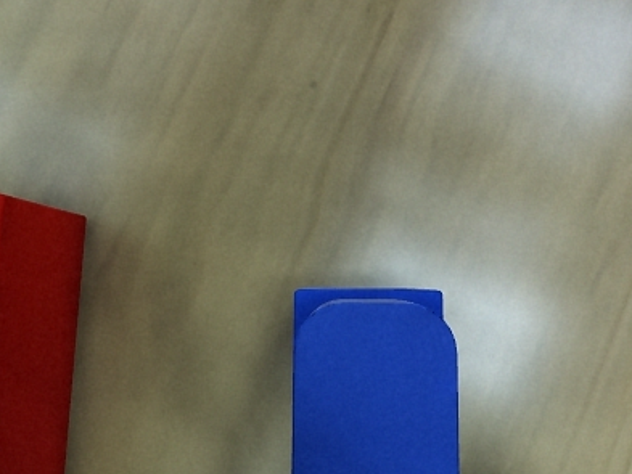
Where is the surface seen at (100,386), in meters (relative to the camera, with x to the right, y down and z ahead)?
(-0.060, 0.041, 0.151)

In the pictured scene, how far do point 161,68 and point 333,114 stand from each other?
0.171 feet

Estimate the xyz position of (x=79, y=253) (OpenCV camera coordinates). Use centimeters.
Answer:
(-6.6, 0.4, 15.2)

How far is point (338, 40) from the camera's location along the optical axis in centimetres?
15.7

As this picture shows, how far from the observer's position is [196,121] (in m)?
0.16

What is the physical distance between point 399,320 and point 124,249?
0.09 m

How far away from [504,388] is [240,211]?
3.48 inches

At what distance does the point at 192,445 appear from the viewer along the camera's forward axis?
0.488 ft

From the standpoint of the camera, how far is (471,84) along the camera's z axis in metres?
0.15

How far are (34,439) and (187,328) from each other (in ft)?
0.14

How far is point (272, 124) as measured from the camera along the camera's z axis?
0.16 m

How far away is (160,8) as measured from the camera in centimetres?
16.0

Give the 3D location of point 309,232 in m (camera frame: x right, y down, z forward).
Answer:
(-0.002, -0.001, 0.152)

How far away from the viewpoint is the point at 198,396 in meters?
0.15

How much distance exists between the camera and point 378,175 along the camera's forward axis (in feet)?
0.50

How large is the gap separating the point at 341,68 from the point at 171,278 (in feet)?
0.26

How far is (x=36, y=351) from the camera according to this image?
0.13 metres

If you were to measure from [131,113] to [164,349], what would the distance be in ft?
0.23
